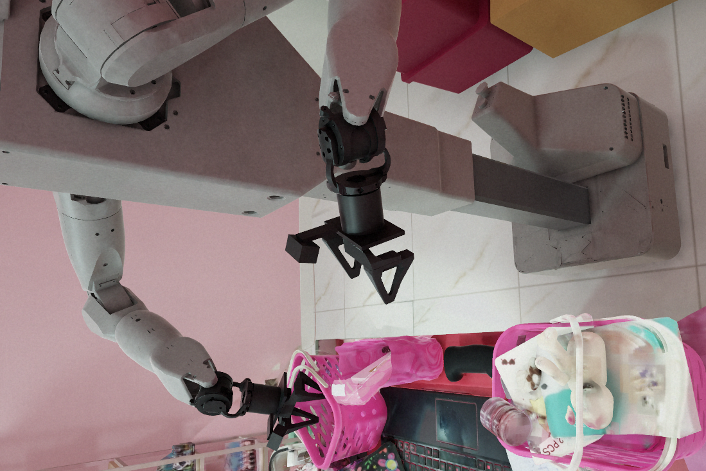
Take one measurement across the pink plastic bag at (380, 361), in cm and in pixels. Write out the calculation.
True size ~ 21.2 cm
Edges: (338, 366), (443, 356)
Size in pixels = sqrt((443 - 338)**2 + (366 - 356)**2) = 105 px
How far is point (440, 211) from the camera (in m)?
1.241
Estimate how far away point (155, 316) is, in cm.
107.9
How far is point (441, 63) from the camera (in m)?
2.084
